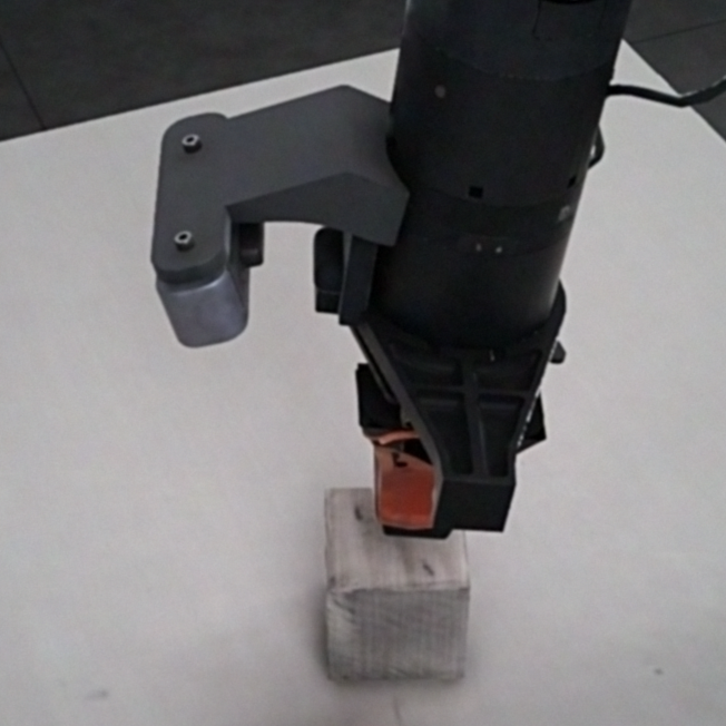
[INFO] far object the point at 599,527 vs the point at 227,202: the point at 599,527
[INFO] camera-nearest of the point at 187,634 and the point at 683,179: the point at 187,634
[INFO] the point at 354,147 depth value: 47.7 centimeters
